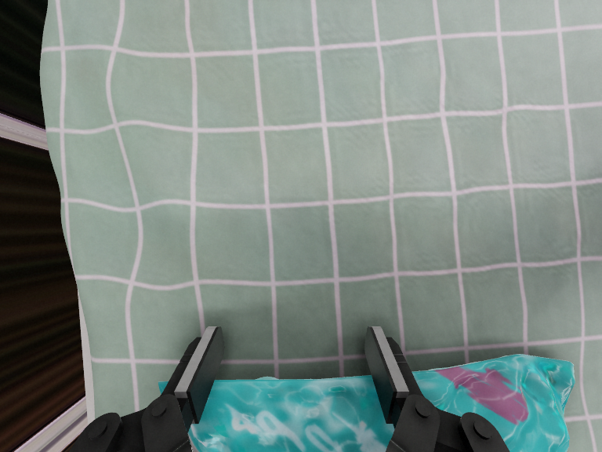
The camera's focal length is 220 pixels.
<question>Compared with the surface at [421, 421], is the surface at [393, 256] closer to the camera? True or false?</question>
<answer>false</answer>
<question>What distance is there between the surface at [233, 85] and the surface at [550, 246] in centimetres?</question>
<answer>I'd say 22.9 centimeters.</answer>
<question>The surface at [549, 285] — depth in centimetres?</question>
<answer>The camera is 14.0 centimeters from the surface at [549, 285].</answer>
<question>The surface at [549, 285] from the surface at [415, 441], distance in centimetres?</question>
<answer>Approximately 14.1 centimeters.</answer>
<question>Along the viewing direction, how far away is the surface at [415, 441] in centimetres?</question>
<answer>The surface at [415, 441] sits about 7.5 centimeters away.</answer>
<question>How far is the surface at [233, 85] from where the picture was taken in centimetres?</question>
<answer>It's roughly 14.1 centimeters from the lens.</answer>
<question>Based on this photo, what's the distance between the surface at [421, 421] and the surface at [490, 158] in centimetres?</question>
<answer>That's roughly 15.2 centimeters.</answer>
